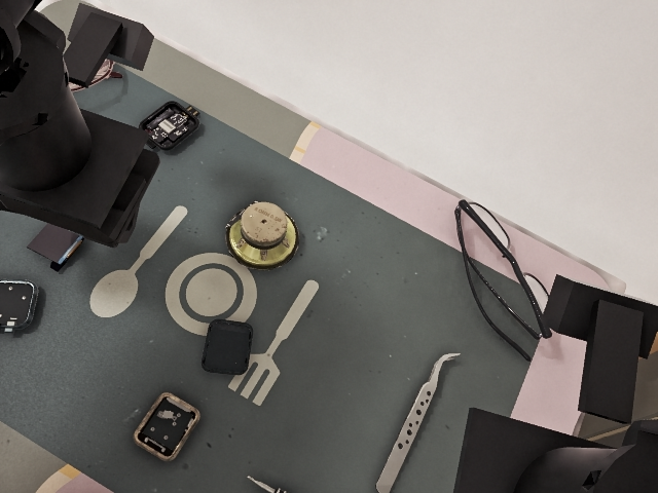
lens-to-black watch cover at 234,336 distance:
18.0 in
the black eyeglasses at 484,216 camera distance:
20.4 in
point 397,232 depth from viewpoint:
20.4 in
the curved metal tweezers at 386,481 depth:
16.7 in
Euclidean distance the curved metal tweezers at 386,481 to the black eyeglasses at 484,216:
9.1 in
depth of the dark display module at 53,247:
18.3 in
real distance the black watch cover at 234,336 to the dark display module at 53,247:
6.1 in
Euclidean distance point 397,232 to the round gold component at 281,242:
4.0 in
